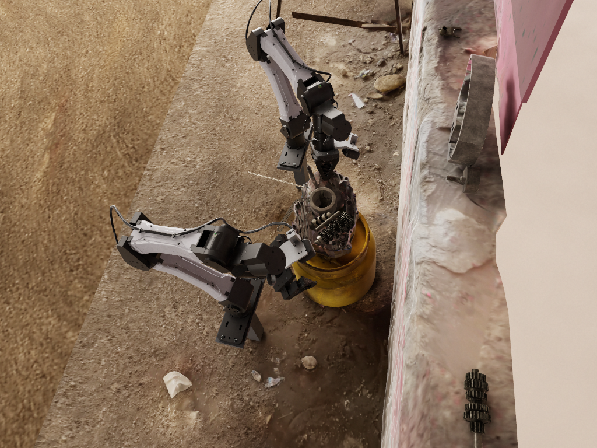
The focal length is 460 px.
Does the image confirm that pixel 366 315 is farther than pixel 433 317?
Yes

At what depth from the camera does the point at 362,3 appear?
7.554 ft

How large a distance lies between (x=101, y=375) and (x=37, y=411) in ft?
0.70

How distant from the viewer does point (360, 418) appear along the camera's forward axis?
4.443 feet

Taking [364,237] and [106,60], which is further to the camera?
[106,60]

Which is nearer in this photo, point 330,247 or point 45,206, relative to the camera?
point 330,247

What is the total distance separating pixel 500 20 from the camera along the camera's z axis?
47.37 inches

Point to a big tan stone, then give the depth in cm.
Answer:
(382, 84), 193.8 cm

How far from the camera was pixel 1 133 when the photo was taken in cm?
208.7

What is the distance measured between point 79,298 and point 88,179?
1.731 feet

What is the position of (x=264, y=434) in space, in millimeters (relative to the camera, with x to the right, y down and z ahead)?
(-100, 618, 1355)

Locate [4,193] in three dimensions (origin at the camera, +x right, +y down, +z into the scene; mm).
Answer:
(-1218, -124, 1909)

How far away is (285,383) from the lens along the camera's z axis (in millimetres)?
1423

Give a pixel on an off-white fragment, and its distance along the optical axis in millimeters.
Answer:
(171, 380), 1439 millimeters

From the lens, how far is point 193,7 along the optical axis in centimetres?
242.1

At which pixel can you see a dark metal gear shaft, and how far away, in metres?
(474, 408), 0.774 metres

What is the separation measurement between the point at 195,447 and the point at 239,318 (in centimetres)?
42.8

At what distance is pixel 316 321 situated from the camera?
1.51m

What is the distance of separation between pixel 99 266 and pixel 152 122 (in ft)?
2.28

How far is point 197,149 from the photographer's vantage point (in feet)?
6.33
